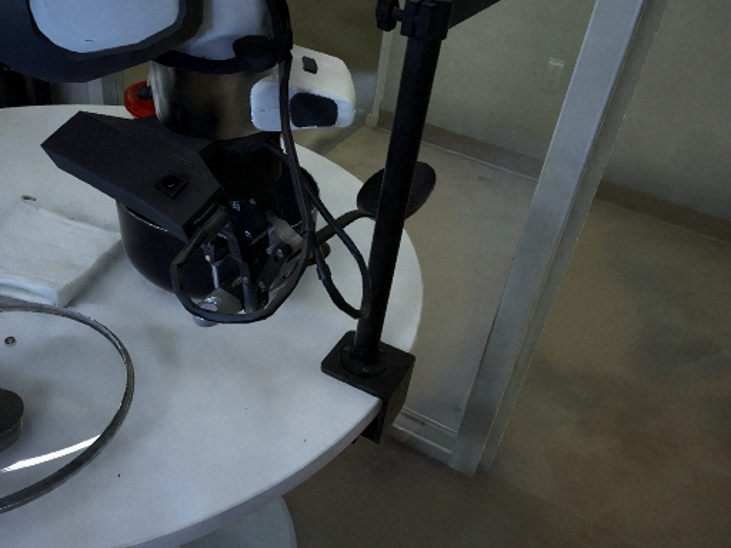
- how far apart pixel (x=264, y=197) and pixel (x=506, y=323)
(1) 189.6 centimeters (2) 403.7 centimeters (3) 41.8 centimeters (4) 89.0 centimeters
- (4)
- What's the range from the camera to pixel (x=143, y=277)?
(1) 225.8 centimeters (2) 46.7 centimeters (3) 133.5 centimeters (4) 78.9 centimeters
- (4)
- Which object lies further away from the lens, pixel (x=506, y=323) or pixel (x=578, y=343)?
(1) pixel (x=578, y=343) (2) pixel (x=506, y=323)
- (1)
